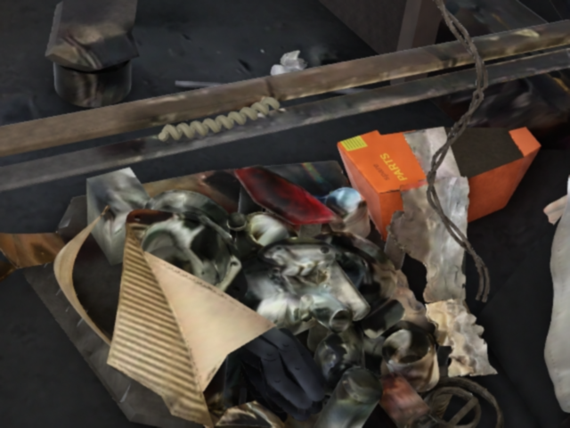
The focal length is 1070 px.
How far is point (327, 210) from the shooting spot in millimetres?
699

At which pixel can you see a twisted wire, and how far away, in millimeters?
[451, 19], 548 millimeters

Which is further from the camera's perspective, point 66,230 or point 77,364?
point 66,230

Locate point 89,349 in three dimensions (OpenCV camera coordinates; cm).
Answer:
(-11.9, 8.3, 64.9)

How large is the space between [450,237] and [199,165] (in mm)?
202

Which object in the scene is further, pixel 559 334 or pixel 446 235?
pixel 446 235

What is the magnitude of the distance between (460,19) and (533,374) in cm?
32.0

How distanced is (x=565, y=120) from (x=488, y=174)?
0.069 meters

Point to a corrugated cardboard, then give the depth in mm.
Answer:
(191,345), 526 mm

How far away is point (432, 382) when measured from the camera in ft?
2.101

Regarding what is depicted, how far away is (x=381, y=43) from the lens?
92.0 centimetres

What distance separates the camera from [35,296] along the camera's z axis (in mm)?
679

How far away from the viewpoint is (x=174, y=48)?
35.62 inches

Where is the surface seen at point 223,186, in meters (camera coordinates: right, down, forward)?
(-0.043, -0.019, 0.761)

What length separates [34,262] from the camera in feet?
2.135

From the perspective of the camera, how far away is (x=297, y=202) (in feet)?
2.293

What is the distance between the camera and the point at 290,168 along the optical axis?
2.573ft

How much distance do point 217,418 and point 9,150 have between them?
206 mm

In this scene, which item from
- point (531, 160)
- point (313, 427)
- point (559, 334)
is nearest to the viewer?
point (559, 334)
